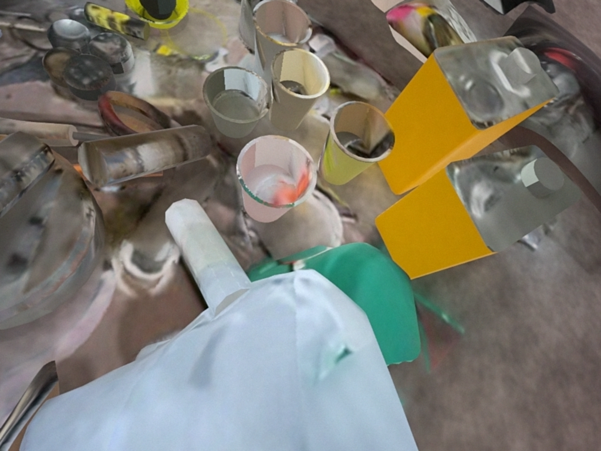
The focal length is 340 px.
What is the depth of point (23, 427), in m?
0.23
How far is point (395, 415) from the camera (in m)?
0.26
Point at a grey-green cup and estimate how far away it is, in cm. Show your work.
Pixel: (232, 111)
Edges: (224, 67), (252, 129)
Apparent size = sqrt((252 - 224)**2 + (129 - 67)**2) = 68 px
Real size ~ 8.7 cm
Depth = focal length * real size / apparent size = 340 * 8.7 / 68 = 43.5 cm
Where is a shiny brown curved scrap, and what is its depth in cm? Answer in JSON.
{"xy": [12, 432], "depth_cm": 22.7}
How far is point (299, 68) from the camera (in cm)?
46.7
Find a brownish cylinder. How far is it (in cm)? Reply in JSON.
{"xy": [117, 165], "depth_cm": 31.9}
